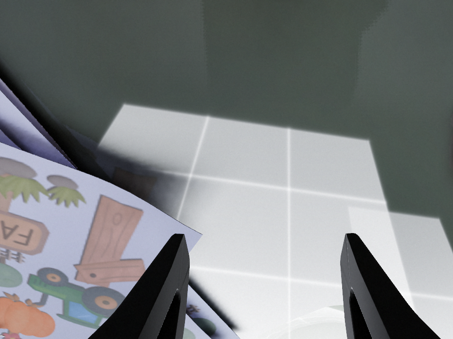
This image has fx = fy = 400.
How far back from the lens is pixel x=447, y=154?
15.0 centimetres
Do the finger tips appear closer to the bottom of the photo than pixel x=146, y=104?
yes
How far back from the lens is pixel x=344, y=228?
17.7 centimetres
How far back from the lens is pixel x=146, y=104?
14.2 centimetres
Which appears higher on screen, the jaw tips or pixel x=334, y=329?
the jaw tips
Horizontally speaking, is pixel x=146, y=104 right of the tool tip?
no
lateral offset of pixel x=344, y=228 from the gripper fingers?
3.5 centimetres right
